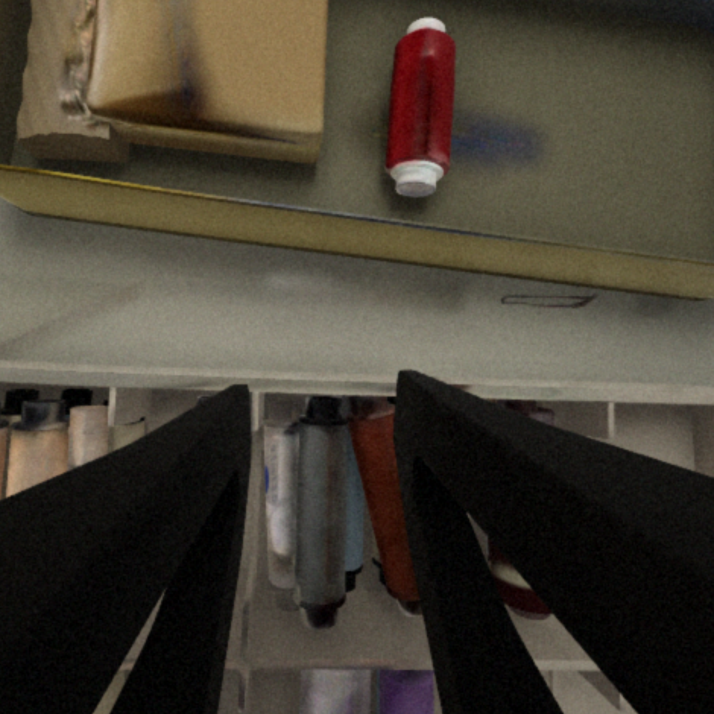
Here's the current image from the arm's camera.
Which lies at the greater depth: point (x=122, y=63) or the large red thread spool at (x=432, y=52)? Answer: the large red thread spool at (x=432, y=52)
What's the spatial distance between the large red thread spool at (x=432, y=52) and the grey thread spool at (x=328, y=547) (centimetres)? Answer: 15.3 centimetres
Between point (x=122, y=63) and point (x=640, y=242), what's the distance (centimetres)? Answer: 18.5 centimetres
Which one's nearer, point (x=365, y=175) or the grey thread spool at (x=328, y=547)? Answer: the grey thread spool at (x=328, y=547)
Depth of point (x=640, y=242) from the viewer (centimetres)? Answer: 17.5 centimetres
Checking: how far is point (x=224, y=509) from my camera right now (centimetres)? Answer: 6.8 centimetres
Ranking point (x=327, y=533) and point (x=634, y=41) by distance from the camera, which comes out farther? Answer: point (x=634, y=41)
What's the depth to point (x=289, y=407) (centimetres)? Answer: 14.3 centimetres
